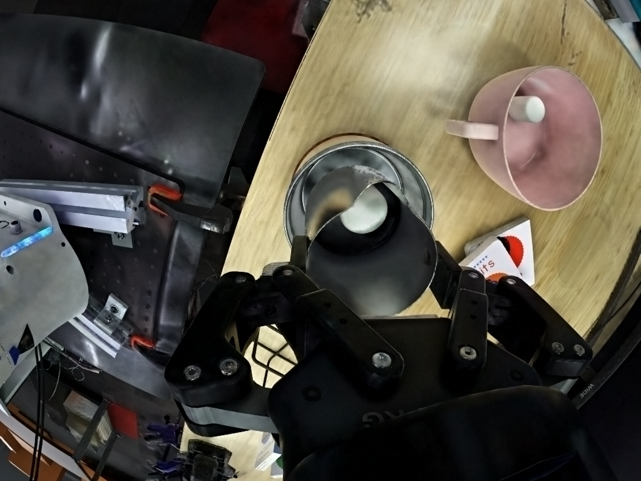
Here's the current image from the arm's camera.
tool-frame up/down offset to the black wire holder near x=254, y=352: 12 cm down.
fingertip-to-pink container near x=564, y=142 distance: 26 cm.
left/right shift for the black wire holder near x=254, y=352: 9 cm to the left.
the white marshmallow near x=526, y=106 lateral displacement from the fingertips: 17 cm to the right.
fingertips to the black wire holder near x=254, y=352 along approach axis: 4 cm.
